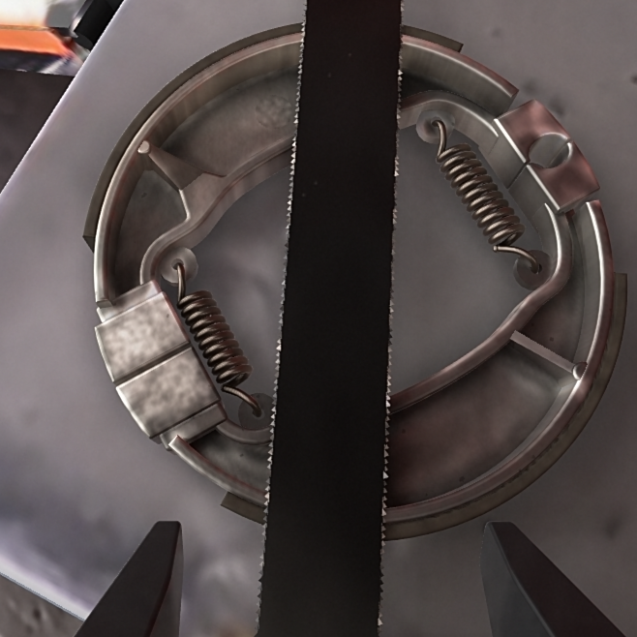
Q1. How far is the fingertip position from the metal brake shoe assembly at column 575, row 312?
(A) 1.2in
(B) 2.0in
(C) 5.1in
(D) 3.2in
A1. (D)

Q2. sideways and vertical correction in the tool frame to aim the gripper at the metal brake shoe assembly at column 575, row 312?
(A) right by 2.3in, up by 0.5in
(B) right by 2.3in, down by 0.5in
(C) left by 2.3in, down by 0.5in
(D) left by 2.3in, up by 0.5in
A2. (A)

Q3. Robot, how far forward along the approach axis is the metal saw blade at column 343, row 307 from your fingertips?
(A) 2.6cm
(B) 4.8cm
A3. (B)

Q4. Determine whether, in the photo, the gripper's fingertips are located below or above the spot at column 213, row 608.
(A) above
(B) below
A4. (A)

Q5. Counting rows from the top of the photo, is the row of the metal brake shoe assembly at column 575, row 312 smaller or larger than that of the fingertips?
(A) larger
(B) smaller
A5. (B)

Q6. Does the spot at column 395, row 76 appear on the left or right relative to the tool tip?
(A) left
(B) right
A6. (B)

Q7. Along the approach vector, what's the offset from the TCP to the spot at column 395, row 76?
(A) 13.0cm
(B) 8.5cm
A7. (B)

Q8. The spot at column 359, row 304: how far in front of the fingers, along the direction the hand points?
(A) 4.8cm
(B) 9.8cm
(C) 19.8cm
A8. (A)

